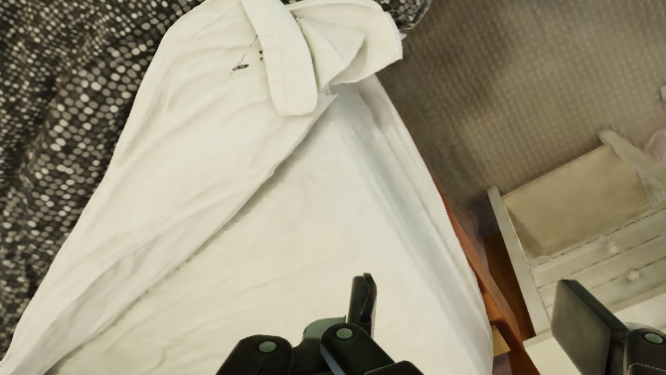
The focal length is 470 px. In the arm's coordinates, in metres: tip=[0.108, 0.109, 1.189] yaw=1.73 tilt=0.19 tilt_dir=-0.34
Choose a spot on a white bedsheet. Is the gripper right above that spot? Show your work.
White bedsheet: pixel (221, 144)
Where the gripper would land: (429, 34)
Error right in the image ≈ -0.247 m
Error up in the image ≈ -0.071 m
Image right, in the arm's axes = (cos(yaw), sin(yaw)) = (cos(1.73), sin(1.73)) = (-0.159, 0.987)
Image up, in the arm's axes = (-sin(yaw), cos(yaw)) = (-0.987, -0.159)
Move = error right × image right + error up × image up = -0.247 × (-0.159, 0.987) + (-0.071) × (-0.987, -0.159) = (0.109, -0.233) m
Goal = tip + move = (0.108, 0.109) + (0.109, -0.233) = (0.217, -0.124) m
Length of the move = √(0.109² + (-0.233)²) = 0.257 m
Lined up (within 0.02 m)? 0.257 ≥ 0.02, so no
